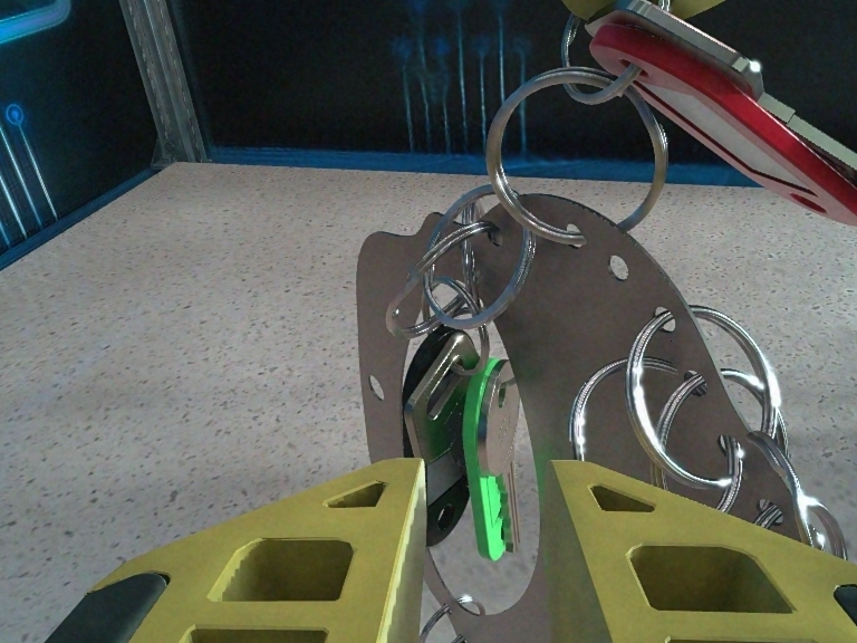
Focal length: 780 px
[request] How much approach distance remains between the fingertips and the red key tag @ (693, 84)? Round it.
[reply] 2 centimetres
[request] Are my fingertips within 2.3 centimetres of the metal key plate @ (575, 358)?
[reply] No
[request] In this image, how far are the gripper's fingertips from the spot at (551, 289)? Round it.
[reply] 4 centimetres
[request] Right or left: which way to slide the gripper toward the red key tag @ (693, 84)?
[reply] Right
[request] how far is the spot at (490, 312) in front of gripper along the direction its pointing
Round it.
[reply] 3 centimetres
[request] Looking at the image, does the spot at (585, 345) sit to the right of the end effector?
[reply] Yes
